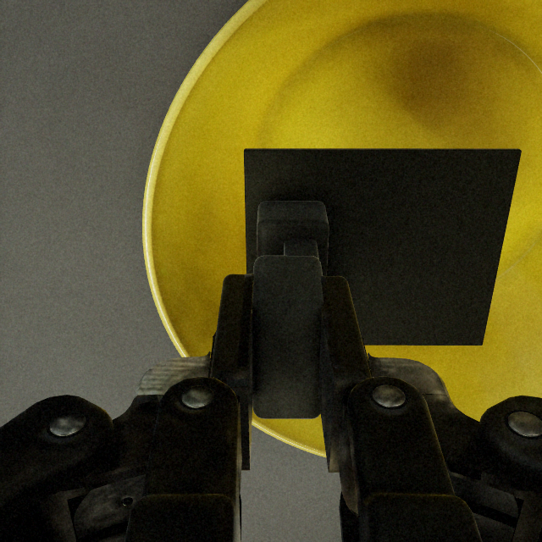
**closer one? the dark square plate at x=457, y=204 / the point at x=534, y=279**
dark square plate at x=457, y=204

**distance from camera to the point at x=19, y=79? [centimetres]**
21.6

**Work out how far the point at x=210, y=282 is from the camera's viewpoint. [centimetres]**
20.7

